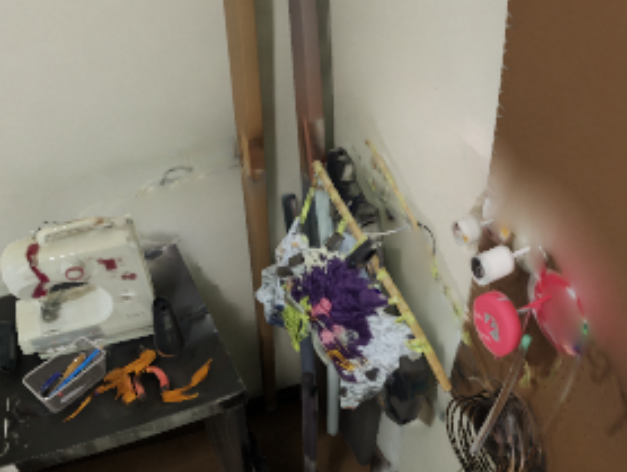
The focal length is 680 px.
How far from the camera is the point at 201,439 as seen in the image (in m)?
2.020

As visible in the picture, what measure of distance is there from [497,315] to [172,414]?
0.614 metres

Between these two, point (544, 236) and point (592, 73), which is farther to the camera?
point (544, 236)

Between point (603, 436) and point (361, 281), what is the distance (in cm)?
51.6

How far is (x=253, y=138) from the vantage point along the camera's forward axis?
1368 millimetres

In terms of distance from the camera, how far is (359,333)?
1.265 m

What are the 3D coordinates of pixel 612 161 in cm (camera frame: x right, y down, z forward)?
(36.1, -8.1, 76.1)

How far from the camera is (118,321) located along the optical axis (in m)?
1.266

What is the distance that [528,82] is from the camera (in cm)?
85.6

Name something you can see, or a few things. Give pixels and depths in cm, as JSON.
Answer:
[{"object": "white sewing machine", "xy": [116, 317], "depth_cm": 125.8}, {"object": "clear plastic container", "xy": [86, 378], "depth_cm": 120.1}]

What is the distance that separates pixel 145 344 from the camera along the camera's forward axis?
1312 mm

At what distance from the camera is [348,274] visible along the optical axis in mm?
1240

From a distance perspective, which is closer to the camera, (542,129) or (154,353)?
(542,129)

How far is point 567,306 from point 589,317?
4.7 cm

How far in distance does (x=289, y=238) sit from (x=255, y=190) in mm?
172

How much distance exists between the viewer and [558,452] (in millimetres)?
1041

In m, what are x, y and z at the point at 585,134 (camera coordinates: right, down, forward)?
(0.338, -0.117, 0.790)
